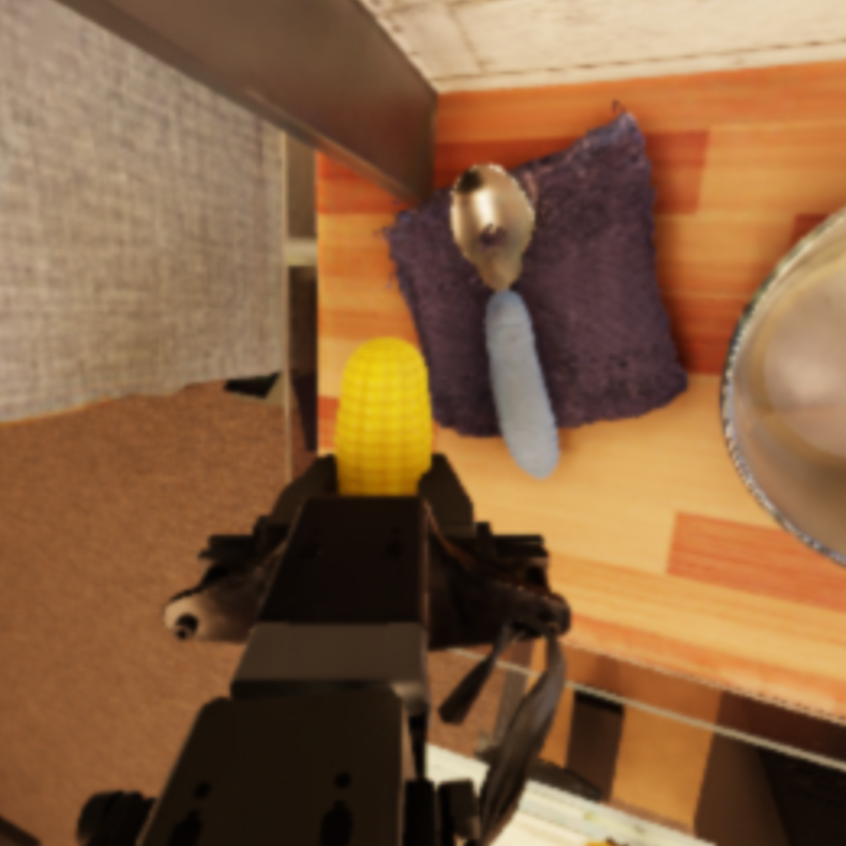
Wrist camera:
Q: Determine which is closer to the fingertips between the spoon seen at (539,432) and the purple towel seen at (588,235).
A: spoon
